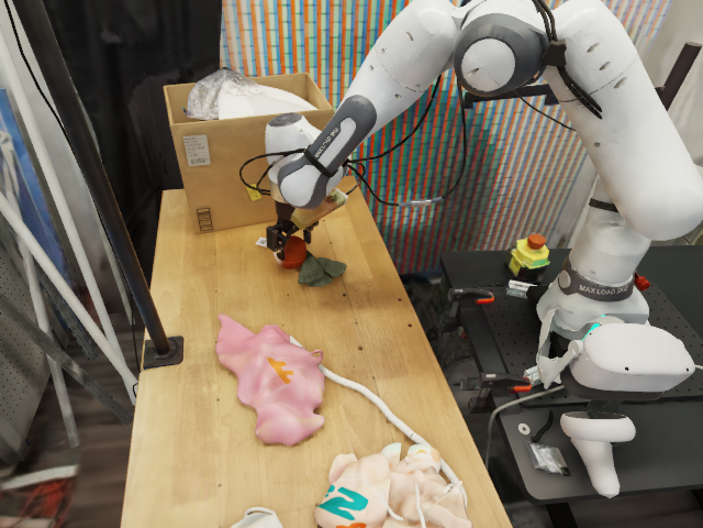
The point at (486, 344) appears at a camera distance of 37.1 inches.
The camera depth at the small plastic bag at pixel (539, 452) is 30.3 inches.
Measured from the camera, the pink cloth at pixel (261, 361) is 33.6 inches away.
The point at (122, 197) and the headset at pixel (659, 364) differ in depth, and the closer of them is the headset at pixel (659, 364).
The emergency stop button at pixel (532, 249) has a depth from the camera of 41.7 inches.
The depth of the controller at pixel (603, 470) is 27.0 inches.
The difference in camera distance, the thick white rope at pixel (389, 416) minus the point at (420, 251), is -49.9 inches.
